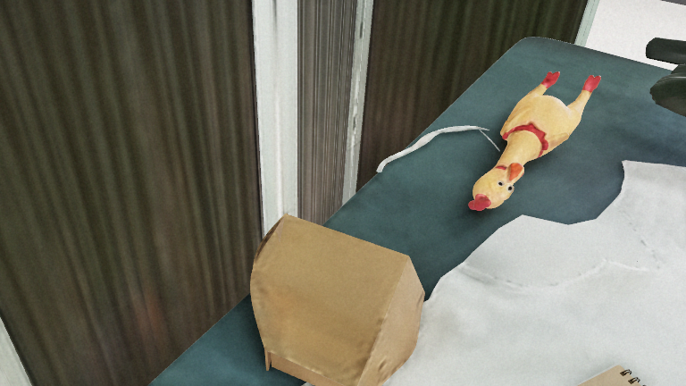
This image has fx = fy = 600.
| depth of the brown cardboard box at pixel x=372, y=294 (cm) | 49 |
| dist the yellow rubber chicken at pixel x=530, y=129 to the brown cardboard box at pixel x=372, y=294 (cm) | 35 |
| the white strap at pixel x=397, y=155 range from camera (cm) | 75 |
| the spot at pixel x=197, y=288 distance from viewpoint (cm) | 93 |
